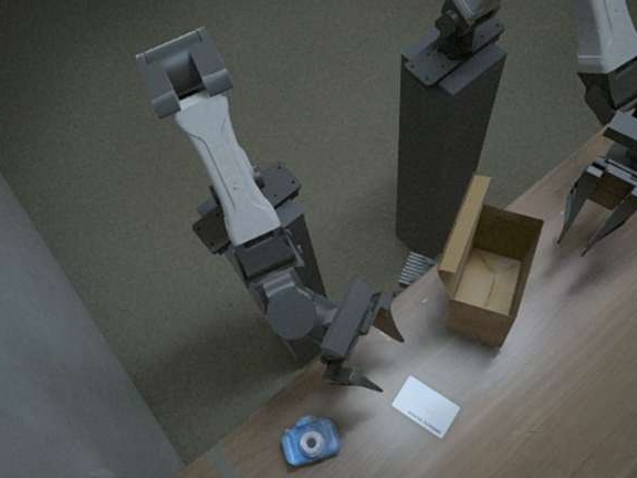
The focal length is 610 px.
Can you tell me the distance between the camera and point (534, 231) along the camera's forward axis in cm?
89.0

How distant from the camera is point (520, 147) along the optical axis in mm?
2059

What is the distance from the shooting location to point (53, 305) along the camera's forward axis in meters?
1.637

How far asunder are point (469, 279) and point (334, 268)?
98.3 centimetres

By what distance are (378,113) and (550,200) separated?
1219 millimetres

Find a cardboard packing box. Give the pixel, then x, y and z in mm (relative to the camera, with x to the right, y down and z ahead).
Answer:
[491, 301], at (273, 99, 968)

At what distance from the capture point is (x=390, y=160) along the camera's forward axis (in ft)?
6.858

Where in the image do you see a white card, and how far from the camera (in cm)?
[424,399], 91.7 cm

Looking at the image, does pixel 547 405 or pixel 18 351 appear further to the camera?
pixel 18 351

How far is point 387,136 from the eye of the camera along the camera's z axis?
2.131 meters

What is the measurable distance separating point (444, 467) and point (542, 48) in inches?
70.40

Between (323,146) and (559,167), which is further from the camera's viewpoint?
(323,146)

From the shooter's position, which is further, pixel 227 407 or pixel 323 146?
pixel 323 146

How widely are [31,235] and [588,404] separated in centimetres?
175.7

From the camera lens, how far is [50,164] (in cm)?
223.6

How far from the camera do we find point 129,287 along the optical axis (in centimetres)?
199.9

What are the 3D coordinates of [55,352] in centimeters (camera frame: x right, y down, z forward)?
(-60.6, 26.2, 137.9)

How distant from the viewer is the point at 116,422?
1439 mm

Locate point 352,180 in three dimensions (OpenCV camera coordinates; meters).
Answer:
(0.114, -0.198, 2.074)
